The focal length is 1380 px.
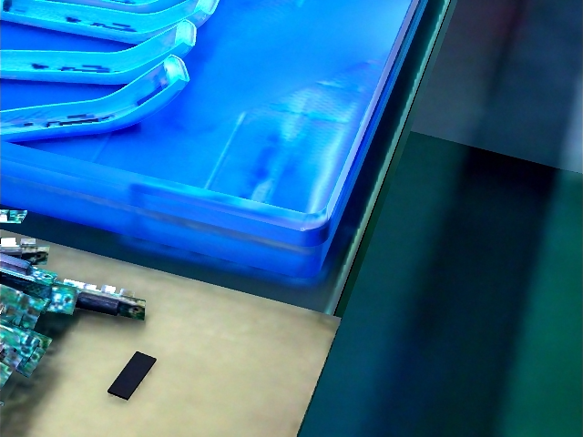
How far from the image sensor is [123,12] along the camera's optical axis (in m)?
0.926

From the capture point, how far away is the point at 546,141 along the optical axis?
221.6 cm

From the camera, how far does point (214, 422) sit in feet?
2.223

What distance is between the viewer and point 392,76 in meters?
0.843

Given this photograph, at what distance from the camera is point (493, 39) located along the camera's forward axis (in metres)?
2.429

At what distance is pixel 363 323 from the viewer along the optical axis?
73.97 inches

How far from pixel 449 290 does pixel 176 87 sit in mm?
1163

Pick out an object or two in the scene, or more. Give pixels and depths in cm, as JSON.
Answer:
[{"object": "blue housing", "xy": [118, 109], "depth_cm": 85.5}, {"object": "green circuit board", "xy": [16, 218], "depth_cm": 71.9}, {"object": "black rectangular block", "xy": [135, 378], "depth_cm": 69.3}]

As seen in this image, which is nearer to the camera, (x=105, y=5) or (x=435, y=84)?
(x=105, y=5)

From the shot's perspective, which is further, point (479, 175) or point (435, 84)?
point (435, 84)

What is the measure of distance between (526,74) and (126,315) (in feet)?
5.666

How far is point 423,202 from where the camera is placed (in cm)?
208.1

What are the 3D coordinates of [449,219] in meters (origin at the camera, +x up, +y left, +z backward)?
(-0.002, -0.235, -2.055)

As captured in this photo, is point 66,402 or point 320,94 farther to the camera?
point 320,94

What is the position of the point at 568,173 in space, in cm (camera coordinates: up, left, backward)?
(7.0, -43.3, -215.9)

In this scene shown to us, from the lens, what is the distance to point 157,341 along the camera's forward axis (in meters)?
0.716

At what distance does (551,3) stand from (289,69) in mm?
1720

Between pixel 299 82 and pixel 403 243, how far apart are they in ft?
3.698
